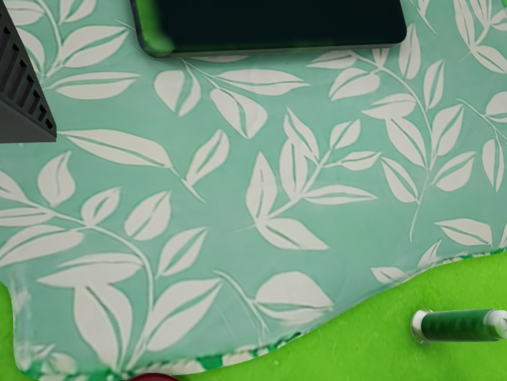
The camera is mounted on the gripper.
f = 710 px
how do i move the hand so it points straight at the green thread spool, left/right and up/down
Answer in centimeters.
14.3 centimetres to the right, then 0.5 centimetres up.
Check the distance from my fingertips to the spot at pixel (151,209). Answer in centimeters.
About 15.8 centimetres.
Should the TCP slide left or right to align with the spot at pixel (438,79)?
Right.
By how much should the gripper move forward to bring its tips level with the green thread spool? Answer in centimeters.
About 21.8 centimetres.
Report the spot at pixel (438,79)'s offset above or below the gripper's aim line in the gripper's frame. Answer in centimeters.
16.6 centimetres up.
